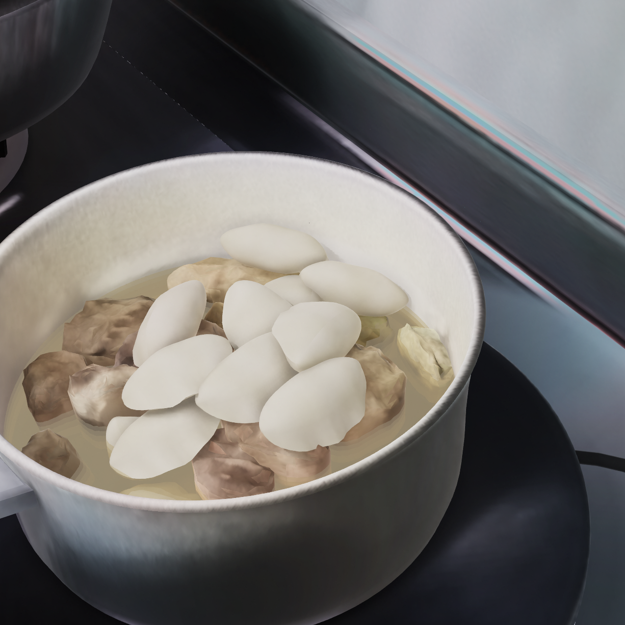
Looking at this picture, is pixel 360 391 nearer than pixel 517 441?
Yes

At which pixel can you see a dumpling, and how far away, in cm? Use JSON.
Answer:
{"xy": [295, 415], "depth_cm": 48.1}

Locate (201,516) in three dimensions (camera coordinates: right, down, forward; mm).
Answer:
(-34, 64, 426)

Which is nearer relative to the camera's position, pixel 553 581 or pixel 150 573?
pixel 150 573

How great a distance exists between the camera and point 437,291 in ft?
1.75

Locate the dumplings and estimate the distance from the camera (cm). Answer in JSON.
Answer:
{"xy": [310, 336], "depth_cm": 49.9}

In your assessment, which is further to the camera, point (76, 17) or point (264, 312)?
point (76, 17)

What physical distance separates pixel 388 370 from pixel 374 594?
0.08 m

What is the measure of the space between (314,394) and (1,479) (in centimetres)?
11.2

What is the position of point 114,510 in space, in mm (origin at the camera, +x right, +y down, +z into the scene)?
(-62, 63, 431)

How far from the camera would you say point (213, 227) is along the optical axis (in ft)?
1.90

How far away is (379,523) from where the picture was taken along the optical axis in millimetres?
461

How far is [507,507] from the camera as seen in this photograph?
52.9 cm

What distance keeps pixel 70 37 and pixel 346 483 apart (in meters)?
0.36

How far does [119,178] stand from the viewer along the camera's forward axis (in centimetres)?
55.2

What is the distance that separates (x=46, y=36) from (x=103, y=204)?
0.17 m

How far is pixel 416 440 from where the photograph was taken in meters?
0.45

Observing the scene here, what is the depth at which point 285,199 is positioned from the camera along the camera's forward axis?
567 millimetres

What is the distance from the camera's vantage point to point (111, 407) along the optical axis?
51.4 centimetres
